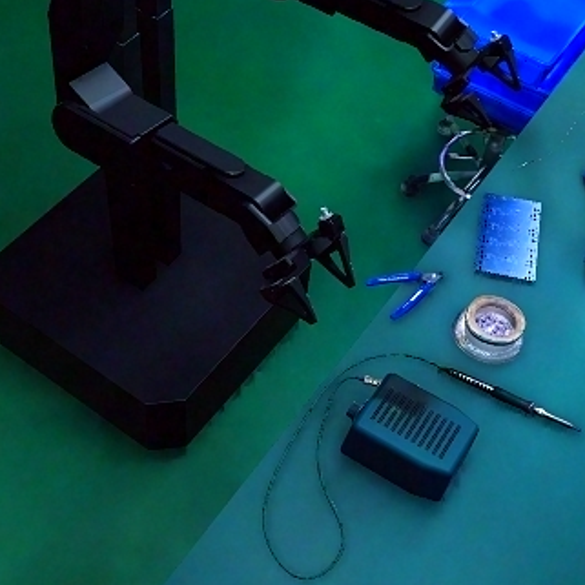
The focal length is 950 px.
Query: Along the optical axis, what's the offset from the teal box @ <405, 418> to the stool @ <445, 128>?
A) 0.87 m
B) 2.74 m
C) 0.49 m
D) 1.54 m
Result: D)
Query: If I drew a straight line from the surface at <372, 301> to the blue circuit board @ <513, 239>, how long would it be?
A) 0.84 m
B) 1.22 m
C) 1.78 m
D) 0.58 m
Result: A)
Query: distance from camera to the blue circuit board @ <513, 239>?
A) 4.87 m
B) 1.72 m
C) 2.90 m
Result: B)
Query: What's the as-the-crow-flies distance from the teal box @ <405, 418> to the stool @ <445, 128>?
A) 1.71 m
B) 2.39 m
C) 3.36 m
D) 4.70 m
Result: A)
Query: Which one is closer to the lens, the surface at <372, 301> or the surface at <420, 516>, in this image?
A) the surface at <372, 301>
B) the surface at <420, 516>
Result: B)
